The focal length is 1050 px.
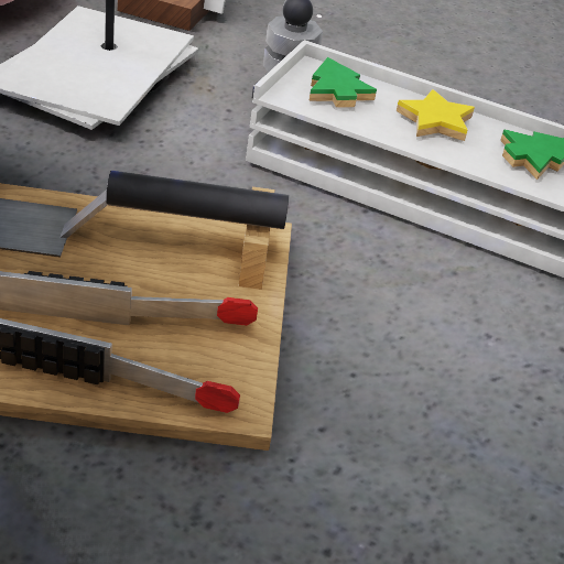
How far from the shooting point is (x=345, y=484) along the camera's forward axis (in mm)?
379

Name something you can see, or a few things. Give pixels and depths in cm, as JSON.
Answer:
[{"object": "black rod", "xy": [108, 43], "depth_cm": 57.4}, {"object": "star", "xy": [436, 116], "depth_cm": 49.6}, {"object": "tree", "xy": [538, 150], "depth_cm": 48.4}, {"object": "spatula", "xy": [134, 192], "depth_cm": 43.3}]

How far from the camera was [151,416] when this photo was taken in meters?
0.381

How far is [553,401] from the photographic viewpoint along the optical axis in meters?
0.425

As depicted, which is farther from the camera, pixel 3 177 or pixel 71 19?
pixel 71 19

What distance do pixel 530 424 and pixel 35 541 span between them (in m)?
0.193

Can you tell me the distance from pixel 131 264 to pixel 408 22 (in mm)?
319

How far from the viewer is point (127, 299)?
0.407 m

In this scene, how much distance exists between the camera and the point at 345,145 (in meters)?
0.509

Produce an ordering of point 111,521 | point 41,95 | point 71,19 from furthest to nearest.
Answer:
1. point 71,19
2. point 41,95
3. point 111,521

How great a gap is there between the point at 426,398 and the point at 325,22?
32.6 cm

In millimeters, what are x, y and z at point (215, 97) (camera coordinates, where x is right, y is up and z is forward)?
(-37, 101, 577)

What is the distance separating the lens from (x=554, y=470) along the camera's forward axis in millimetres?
396

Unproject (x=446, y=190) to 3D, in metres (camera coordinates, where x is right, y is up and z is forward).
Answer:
(0.077, 0.043, 0.490)

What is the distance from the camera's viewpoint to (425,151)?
0.487 m

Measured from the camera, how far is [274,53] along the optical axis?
1.826 ft

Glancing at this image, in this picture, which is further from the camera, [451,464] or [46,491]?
[451,464]

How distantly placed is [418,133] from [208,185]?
112 mm
